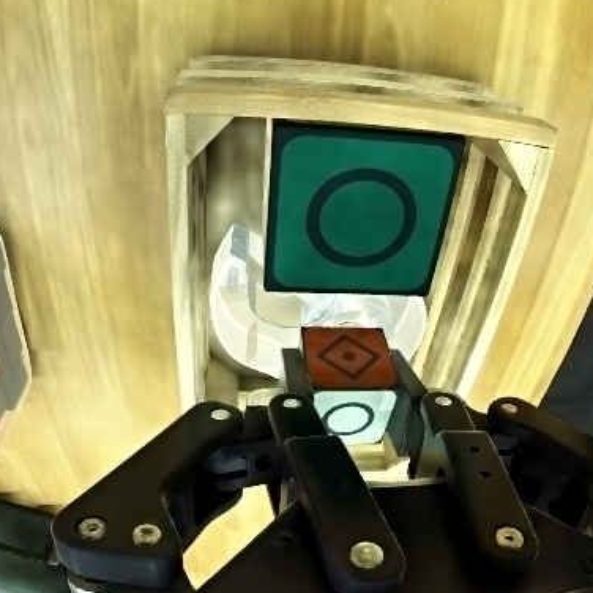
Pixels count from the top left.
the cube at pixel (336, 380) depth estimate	14.6cm
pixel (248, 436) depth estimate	11.7cm
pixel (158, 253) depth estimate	20.2cm
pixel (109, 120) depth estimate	16.6cm
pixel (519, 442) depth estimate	12.3cm
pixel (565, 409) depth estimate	145.4cm
